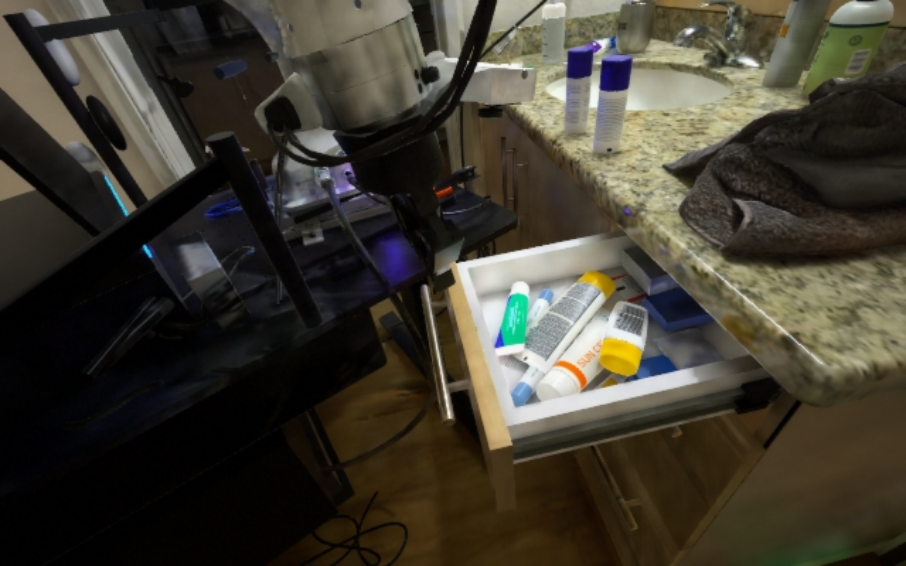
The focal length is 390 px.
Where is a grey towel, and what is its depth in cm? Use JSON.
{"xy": [806, 169], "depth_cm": 35.2}
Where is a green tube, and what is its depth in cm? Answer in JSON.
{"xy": [511, 317], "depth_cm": 47.4}
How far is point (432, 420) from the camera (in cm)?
119.4
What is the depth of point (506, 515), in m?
0.966
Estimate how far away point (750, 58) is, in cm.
80.0
